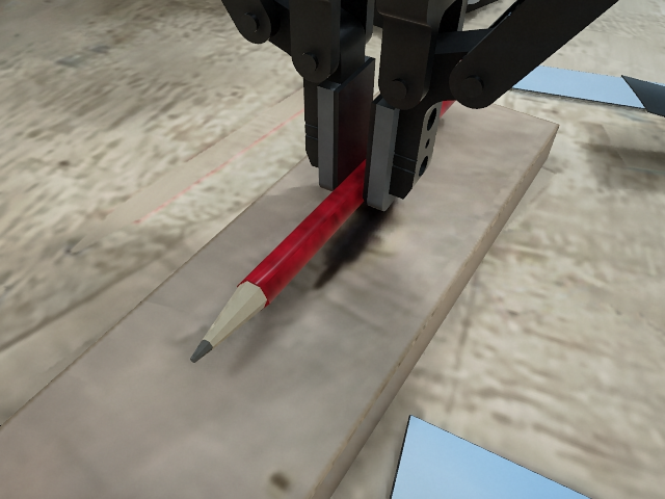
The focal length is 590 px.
- Can you see whether the dark grey strip located at (x=654, y=93) or point (x=224, y=490) is farther from the camera?
- The dark grey strip located at (x=654, y=93)
- need distance point (x=314, y=347) to the red pencil located at (x=344, y=203)
In centimetres, please.
- 4.5 cm
- Estimate the distance between the camera and point (x=432, y=324). In centimetres, please.
- 16.3 cm
- Can you measure point (x=432, y=324) to the dark grey strip located at (x=654, y=93) (centimetres)?
- 16.3 cm
- depth check: point (x=105, y=450) beyond the red pencil located at (x=344, y=203)? True or false?
- False
- distance from camera to point (x=218, y=350) (centimetres)?
- 14.2 cm
- 7 cm — is point (x=295, y=59) closer than that to the camera? True or false?
- False
